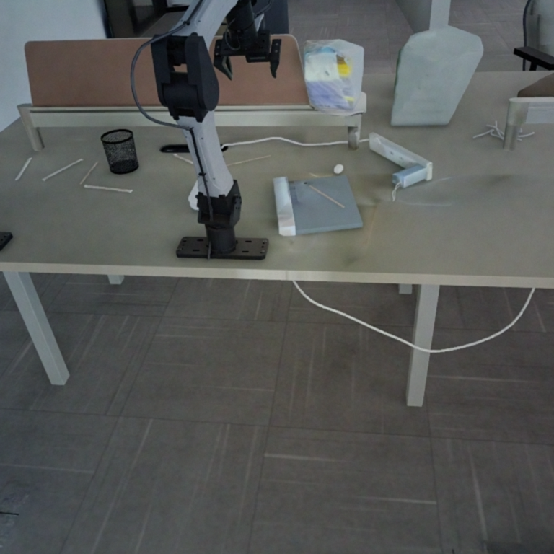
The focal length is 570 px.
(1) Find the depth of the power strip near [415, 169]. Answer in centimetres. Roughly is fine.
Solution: approx. 145cm
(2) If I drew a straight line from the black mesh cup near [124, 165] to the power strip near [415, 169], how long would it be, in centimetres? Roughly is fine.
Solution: approx. 82cm
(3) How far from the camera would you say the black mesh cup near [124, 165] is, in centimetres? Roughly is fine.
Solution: approx. 164cm
